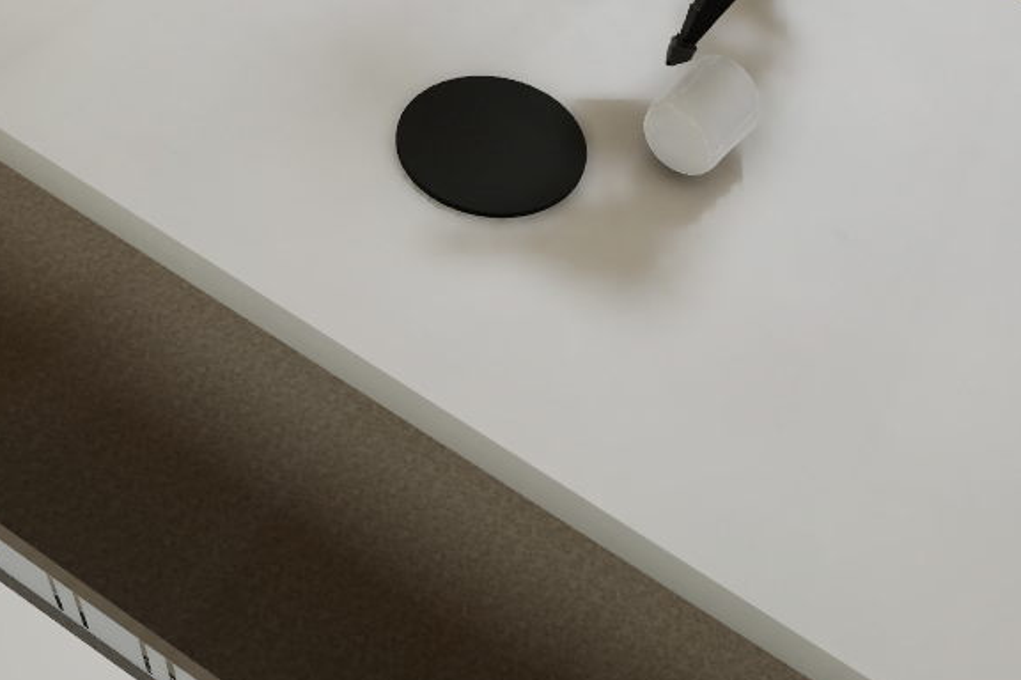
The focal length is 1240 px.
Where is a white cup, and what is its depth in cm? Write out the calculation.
Pixel: (717, 96)
Opposite edges: (659, 157), (747, 74)
Apparent size = √((747 − 659)² + (157 − 74)²) = 121 px
True size ≈ 7.8 cm
Distance from the camera = focal length × true size / apparent size = 1240 × 7.8 / 121 = 79.9 cm
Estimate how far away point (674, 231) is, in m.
0.78
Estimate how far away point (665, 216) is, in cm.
78.3
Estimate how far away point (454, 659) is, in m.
1.32
